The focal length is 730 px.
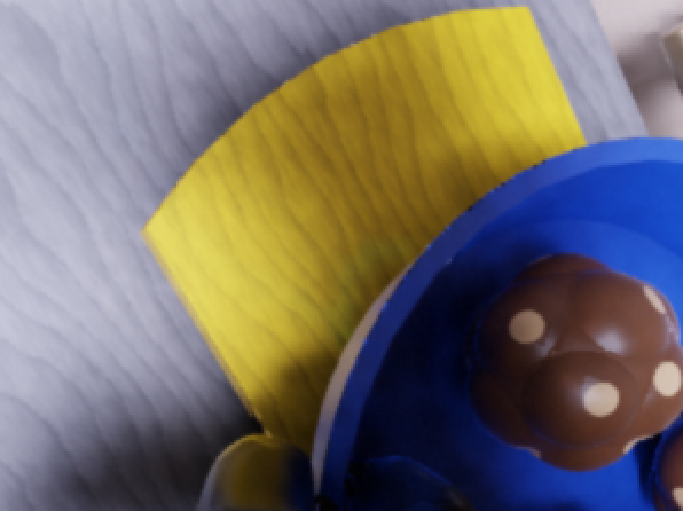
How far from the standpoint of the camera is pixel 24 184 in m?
0.130

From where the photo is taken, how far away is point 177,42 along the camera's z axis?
0.464 ft

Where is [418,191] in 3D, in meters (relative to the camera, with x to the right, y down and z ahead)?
(0.014, -0.012, 0.146)

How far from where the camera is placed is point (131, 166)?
0.450ft

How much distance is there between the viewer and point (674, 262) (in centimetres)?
13.5

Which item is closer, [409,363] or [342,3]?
[409,363]

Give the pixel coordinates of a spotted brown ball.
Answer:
[544, 360]

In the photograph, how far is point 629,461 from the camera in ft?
0.427

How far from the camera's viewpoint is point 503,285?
12.1 centimetres

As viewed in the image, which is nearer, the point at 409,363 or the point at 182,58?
the point at 409,363

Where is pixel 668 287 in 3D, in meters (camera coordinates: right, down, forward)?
(0.057, 0.006, 0.134)

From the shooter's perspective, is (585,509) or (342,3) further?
(342,3)

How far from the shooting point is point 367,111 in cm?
14.3

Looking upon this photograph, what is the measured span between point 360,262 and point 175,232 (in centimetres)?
3.6

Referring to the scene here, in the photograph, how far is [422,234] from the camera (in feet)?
0.478

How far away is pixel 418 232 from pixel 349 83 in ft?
0.100

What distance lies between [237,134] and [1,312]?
0.054 meters

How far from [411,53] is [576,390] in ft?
0.256
